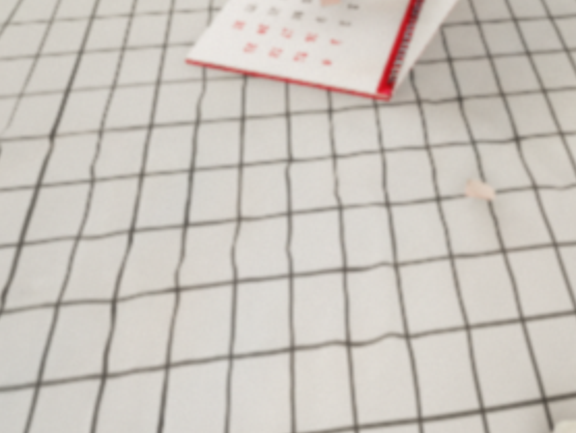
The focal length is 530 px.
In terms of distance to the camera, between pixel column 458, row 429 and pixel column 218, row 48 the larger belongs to pixel column 218, row 48.
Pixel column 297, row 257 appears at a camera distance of 0.386 meters.
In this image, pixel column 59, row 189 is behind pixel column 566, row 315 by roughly 0.103 meters.
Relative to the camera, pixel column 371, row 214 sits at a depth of 0.391 meters.
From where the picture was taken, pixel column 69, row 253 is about 0.415 meters away.
